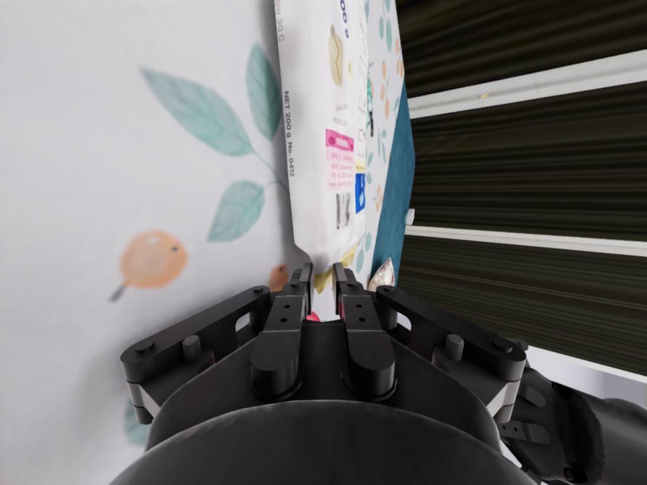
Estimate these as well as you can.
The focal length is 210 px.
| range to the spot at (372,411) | 2.4 cm |
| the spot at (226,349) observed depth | 8.8 cm |
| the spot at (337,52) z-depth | 11.5 cm |
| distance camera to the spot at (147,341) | 6.9 cm |
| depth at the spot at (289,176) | 13.0 cm |
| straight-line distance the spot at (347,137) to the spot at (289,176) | 5.0 cm |
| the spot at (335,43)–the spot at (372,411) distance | 15.5 cm |
